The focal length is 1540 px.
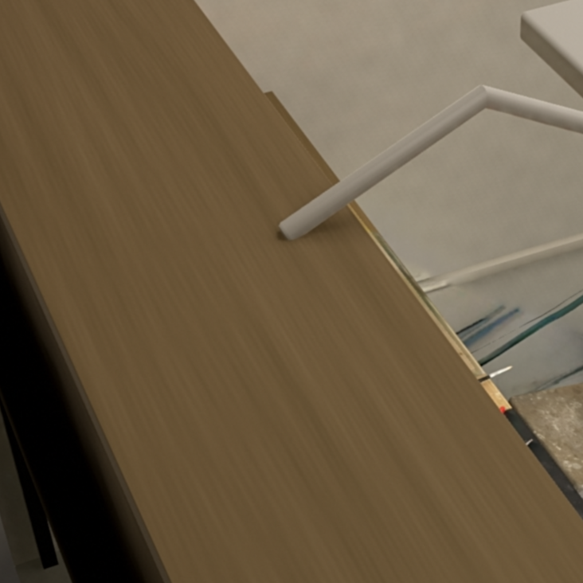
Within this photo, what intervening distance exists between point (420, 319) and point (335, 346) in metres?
0.066

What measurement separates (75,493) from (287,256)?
0.363 metres

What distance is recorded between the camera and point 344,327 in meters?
1.095

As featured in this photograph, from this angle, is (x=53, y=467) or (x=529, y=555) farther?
(x=53, y=467)

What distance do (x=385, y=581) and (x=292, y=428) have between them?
0.147 meters

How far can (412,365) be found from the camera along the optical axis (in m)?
1.059

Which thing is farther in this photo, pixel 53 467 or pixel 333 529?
pixel 53 467

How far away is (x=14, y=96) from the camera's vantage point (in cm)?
136.9

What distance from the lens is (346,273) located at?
1144 millimetres

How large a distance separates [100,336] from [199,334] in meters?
0.071

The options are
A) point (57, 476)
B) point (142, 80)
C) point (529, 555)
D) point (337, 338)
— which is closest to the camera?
point (529, 555)

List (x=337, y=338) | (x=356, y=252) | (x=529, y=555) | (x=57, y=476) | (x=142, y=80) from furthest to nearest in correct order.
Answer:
(x=57, y=476)
(x=142, y=80)
(x=356, y=252)
(x=337, y=338)
(x=529, y=555)

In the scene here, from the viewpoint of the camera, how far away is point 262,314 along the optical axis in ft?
3.650

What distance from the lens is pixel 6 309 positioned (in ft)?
4.960

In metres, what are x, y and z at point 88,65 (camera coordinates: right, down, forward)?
(-0.182, -0.202, 1.403)

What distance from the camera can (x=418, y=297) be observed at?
2.129 metres

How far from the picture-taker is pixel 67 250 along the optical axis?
3.900 feet

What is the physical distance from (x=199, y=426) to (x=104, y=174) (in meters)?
0.317

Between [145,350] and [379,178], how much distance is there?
0.756 feet

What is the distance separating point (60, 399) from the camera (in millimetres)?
1256

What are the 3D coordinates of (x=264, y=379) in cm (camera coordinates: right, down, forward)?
(-1.8, 6.1, 105.8)

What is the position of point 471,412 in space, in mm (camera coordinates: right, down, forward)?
(120, 80, 1019)

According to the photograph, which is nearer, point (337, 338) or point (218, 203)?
point (337, 338)
